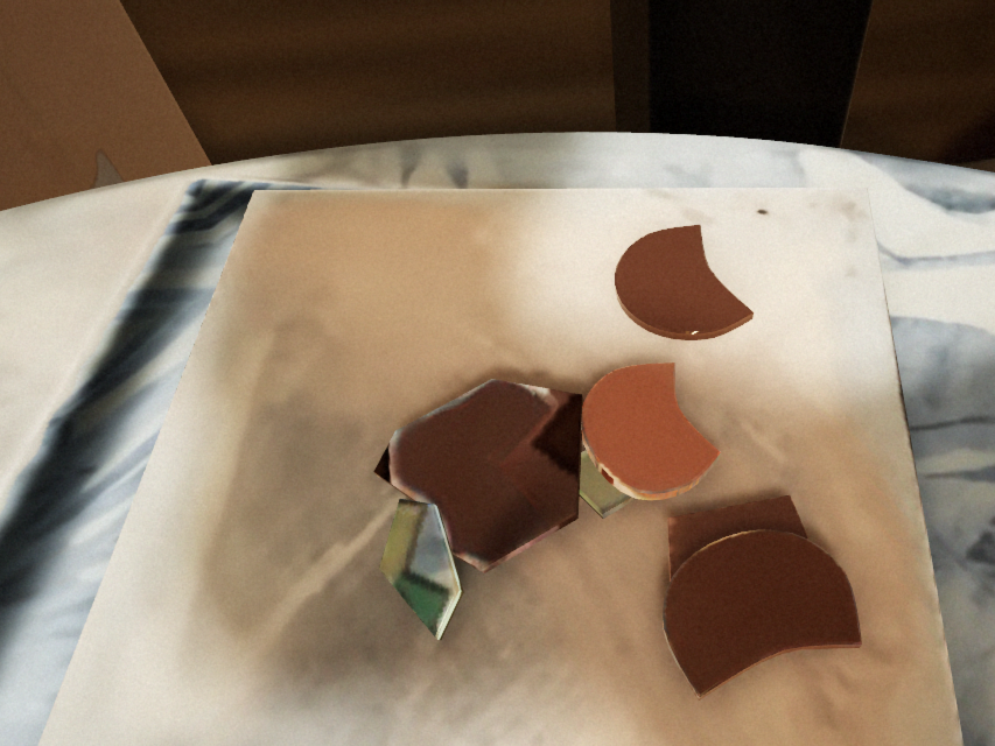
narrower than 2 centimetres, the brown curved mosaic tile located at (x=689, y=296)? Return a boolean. false
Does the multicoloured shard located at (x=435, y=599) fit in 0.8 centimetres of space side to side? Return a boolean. false
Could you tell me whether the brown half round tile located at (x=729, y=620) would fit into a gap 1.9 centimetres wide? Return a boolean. false
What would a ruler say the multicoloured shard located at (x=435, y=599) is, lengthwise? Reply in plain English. 4 centimetres or so.
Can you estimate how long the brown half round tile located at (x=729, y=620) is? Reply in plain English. That's around 5 centimetres.
